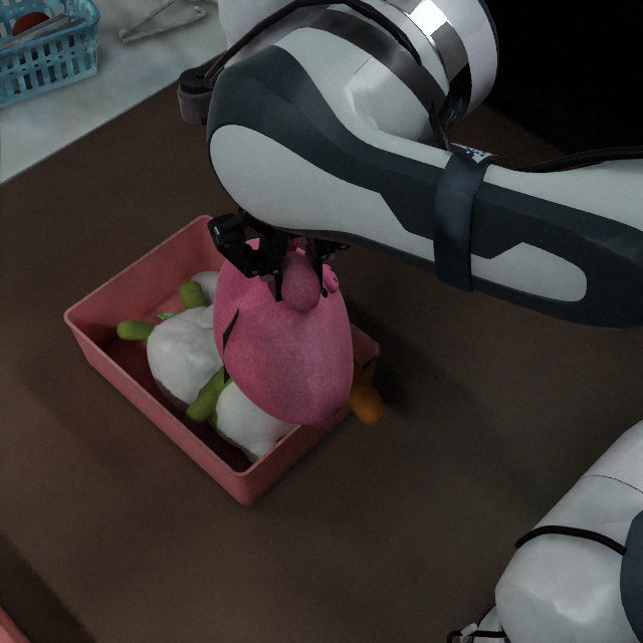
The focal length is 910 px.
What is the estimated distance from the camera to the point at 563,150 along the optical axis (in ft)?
4.739

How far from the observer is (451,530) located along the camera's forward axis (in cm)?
106.4

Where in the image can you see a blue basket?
(89, 59)

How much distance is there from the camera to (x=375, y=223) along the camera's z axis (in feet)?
1.446

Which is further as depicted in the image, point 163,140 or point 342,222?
point 163,140

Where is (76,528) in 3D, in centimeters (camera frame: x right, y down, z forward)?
(-28.4, 24.1, 105.7)

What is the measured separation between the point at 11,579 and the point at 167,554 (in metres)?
0.174

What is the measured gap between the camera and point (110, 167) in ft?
4.613

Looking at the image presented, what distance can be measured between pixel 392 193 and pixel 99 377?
83.4 cm

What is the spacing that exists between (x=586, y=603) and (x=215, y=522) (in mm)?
551

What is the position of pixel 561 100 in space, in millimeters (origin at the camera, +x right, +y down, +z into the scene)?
(367, -337, 1392)

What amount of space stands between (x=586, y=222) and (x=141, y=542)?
79.8cm

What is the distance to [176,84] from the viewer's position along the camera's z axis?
1523mm

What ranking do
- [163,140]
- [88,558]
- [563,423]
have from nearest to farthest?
[88,558] < [563,423] < [163,140]

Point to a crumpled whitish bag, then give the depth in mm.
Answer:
[203, 12], 1635 mm

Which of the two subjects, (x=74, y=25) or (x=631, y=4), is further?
(x=74, y=25)

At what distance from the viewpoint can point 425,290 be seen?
127.3 cm

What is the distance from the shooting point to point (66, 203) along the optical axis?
1.360 metres

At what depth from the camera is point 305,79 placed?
443mm
